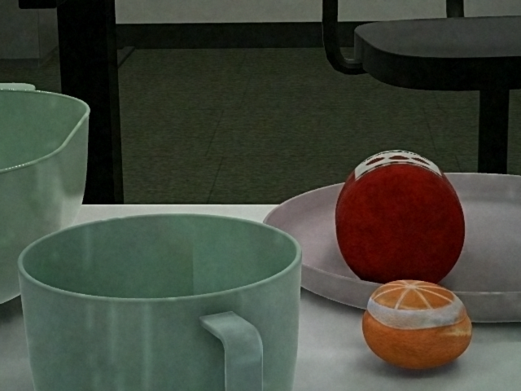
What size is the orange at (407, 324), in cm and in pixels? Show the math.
Real size ≈ 5.6 cm
Edges: (362, 324), (471, 324)
Size in the image = 471 − 362 = 109 px
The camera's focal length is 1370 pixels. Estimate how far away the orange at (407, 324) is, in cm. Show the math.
Depth = focal length × real size ÷ size in the image = 1370 × 5.6 ÷ 109 = 70.4 cm
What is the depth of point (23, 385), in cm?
70.0
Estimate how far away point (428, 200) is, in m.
0.770
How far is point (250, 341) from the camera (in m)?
0.546
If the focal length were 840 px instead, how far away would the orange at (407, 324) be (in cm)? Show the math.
Depth = focal length × real size ÷ size in the image = 840 × 5.6 ÷ 109 = 43.2 cm
